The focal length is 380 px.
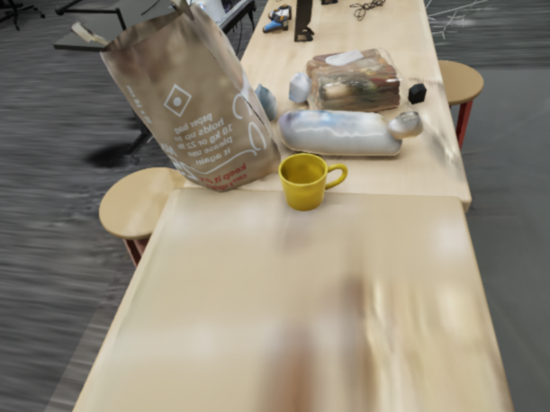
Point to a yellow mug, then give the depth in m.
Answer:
[309, 187], 0.710 m

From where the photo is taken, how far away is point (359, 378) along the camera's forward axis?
0.548 meters

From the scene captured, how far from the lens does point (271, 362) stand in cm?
57.1

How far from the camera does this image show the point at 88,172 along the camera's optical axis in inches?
96.92

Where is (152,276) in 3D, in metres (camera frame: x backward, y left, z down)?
(-0.694, 0.227, 0.131)

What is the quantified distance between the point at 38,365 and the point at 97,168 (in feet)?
4.281

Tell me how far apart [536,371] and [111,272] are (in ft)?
6.089

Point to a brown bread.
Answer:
[380,83]

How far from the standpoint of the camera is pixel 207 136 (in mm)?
709

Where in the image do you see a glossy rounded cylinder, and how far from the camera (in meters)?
[299, 128], 0.851 meters

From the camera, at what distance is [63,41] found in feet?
6.009

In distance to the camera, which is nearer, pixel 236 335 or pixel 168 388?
pixel 168 388

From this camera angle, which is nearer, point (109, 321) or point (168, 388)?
point (168, 388)

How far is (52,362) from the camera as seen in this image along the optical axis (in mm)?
1596

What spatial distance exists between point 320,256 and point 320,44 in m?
0.855

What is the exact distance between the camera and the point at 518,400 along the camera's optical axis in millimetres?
1402

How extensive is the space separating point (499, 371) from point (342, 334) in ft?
0.684

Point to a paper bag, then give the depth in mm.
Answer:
(174,57), 591 mm

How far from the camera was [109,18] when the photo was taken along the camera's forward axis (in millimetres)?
1992

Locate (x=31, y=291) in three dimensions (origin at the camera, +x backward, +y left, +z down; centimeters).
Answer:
(-185.6, 123.0, 43.1)

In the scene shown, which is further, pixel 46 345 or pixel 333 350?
pixel 46 345
